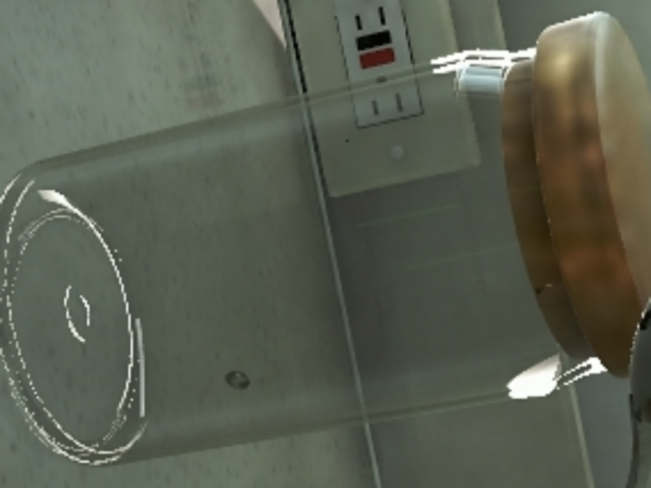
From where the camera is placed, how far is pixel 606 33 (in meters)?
0.559

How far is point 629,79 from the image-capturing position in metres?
0.580

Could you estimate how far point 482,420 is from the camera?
0.874 meters

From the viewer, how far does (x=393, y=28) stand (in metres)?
0.875

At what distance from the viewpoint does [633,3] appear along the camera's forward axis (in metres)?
0.854

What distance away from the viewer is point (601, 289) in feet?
1.719

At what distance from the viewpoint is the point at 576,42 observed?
0.541 meters

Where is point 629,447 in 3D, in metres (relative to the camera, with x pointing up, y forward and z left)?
(-0.097, 0.861, -0.145)

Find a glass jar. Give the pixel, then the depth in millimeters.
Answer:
(108,356), 581 millimeters

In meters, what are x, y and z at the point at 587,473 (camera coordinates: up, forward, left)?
(-0.109, 0.861, -0.125)

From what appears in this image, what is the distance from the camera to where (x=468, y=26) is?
870 mm
